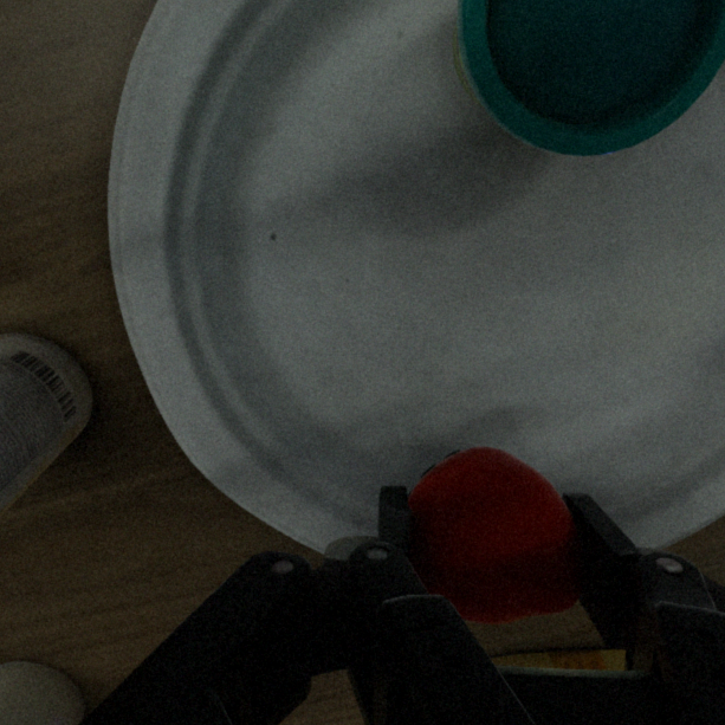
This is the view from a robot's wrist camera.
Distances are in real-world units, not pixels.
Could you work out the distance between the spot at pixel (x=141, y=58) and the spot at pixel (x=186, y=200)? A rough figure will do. ~3 cm.
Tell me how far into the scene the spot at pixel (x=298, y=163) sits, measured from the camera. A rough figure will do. ~17 cm.
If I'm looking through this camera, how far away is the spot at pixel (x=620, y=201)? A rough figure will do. ~17 cm.
